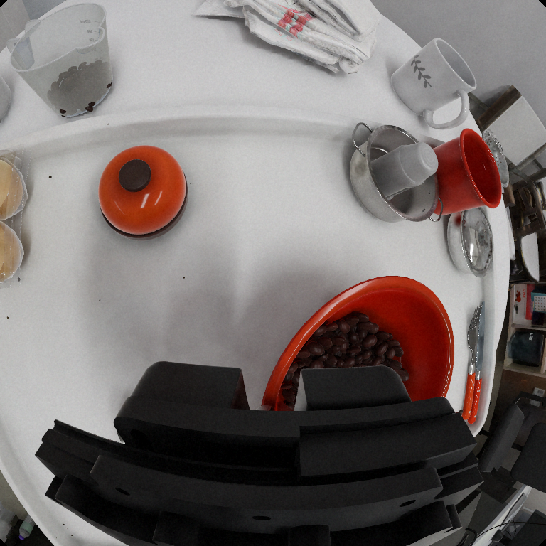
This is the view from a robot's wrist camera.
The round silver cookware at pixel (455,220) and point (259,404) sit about 30.3 cm from each other.
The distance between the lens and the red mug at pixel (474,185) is 18.8 cm.
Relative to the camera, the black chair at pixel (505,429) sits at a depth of 87.7 cm.
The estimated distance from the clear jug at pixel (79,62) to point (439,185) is 34.2 cm.
